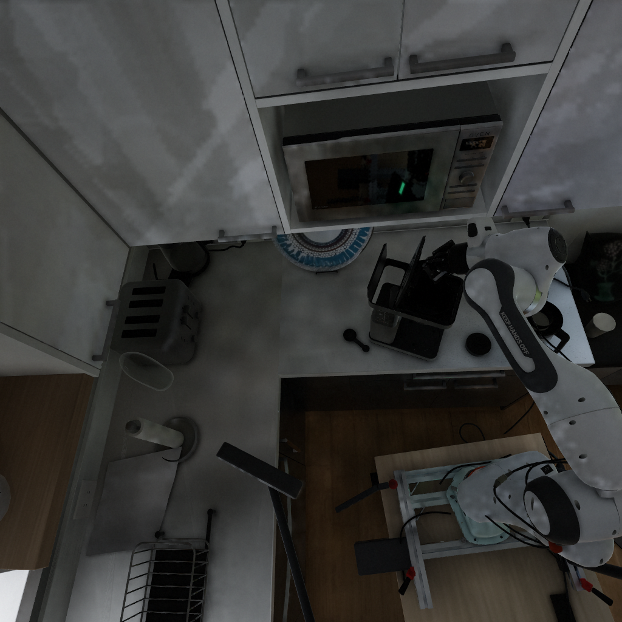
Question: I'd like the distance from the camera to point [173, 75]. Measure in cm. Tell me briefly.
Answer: 69.7 cm, roughly.

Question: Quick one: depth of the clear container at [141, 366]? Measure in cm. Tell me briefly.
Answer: Somewhere near 129.5 cm.

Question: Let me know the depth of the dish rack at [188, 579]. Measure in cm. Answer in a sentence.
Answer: The camera is 117.2 cm from the dish rack at [188, 579].

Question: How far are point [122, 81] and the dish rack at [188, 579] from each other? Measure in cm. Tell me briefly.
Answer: About 134.1 cm.

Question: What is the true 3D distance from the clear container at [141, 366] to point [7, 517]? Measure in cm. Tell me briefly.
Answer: 53.4 cm

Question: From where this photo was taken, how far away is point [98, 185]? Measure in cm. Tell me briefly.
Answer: Close to 94.3 cm.

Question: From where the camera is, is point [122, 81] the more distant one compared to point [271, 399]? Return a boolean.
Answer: false

